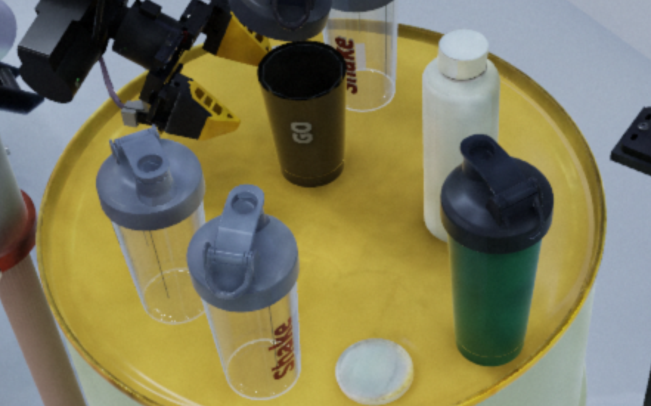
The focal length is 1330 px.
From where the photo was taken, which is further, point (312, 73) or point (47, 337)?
point (47, 337)

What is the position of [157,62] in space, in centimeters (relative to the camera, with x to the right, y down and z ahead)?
(-16.0, -13.3, 130.1)

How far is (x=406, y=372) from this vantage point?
1217mm

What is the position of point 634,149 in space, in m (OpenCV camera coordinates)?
(0.321, -0.056, 1.377)

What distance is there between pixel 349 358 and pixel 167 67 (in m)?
0.339

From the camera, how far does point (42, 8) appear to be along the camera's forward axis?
1.296 metres

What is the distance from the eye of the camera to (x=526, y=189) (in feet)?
3.501

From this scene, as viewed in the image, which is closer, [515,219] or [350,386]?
[515,219]

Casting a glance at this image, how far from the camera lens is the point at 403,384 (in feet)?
3.959

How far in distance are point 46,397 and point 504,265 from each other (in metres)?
0.807

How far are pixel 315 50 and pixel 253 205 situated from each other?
291mm

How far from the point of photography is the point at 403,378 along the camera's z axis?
47.75 inches

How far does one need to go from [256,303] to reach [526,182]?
241mm

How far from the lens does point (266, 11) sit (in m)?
1.220

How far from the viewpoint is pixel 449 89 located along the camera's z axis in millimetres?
1189

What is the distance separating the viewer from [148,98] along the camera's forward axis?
1332mm
